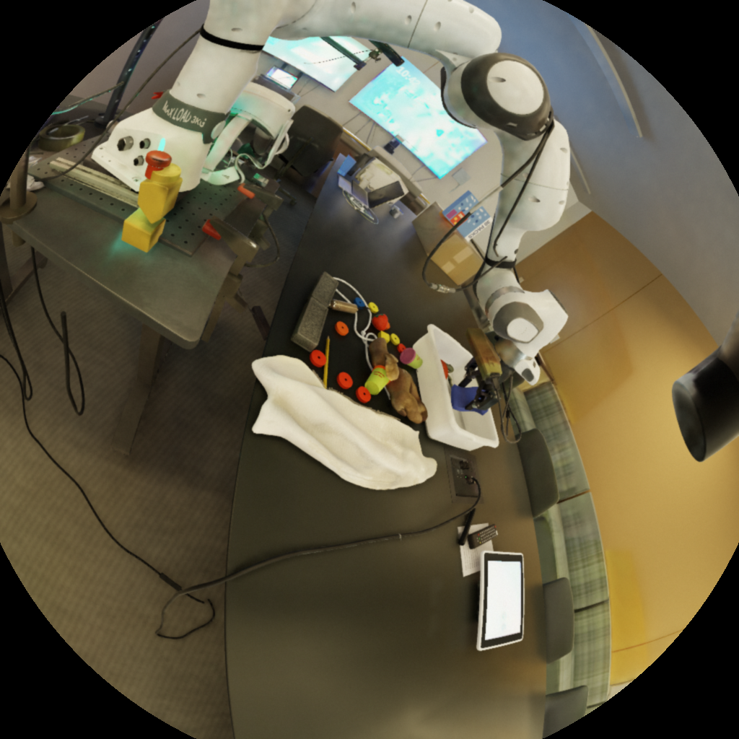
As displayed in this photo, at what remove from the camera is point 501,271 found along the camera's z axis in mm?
512

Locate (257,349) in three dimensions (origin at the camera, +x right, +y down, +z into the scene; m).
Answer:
(-0.573, -0.101, 1.356)

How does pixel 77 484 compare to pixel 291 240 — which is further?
pixel 291 240

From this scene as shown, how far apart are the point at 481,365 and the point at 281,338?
0.402 metres

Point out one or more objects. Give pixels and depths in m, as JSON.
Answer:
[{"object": "cream cloth", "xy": [289, 385], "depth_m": 0.422}, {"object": "whiteboard eraser", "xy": [311, 329], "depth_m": 0.556}, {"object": "tablet", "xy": [491, 608], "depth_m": 0.467}, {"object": "black cable", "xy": [253, 566], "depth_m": 0.273}, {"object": "chair", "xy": [533, 457], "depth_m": 1.132}, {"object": "virtual reality headset", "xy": [270, 105], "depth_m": 0.343}]

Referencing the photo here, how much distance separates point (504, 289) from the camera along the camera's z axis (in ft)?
1.560

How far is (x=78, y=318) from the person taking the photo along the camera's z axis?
704 millimetres

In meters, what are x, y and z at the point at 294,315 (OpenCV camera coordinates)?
(-0.160, -0.115, 0.580)

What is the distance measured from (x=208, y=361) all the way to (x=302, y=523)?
101.8cm

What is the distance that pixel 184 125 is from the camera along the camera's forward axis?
22.1 cm

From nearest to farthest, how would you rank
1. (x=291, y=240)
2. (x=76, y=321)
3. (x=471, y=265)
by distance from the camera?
(x=76, y=321)
(x=471, y=265)
(x=291, y=240)

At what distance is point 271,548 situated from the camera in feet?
1.040

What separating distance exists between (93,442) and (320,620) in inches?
37.53

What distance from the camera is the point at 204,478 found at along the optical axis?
0.881m

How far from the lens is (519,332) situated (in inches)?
18.62

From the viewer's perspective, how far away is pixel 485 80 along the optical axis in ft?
0.526

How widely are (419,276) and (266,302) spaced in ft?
2.915

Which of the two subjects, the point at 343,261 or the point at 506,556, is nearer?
the point at 506,556
